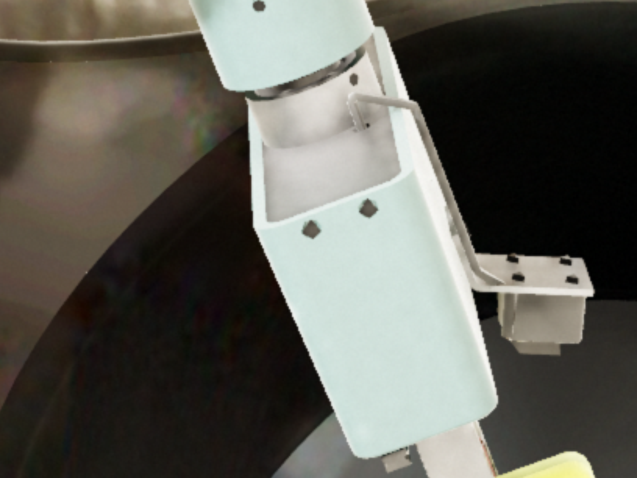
Q1. Estimate depth: the spot at (21, 456). Answer in centimeters.
A1. 108.6 cm

Q2. distance the spot at (21, 456) and the spot at (272, 183)
Answer in centimeters.
A2. 32.3 cm

Q3. Find the depth of the spot at (122, 369). Answer in centimeters.
A3. 112.9 cm

Q4. What's the camera's distance to the spot at (559, 249)? Answer in centimeters.
A4. 122.9 cm

Q5. Give me the depth of the spot at (122, 296). Answer in centimeters.
A5. 111.1 cm

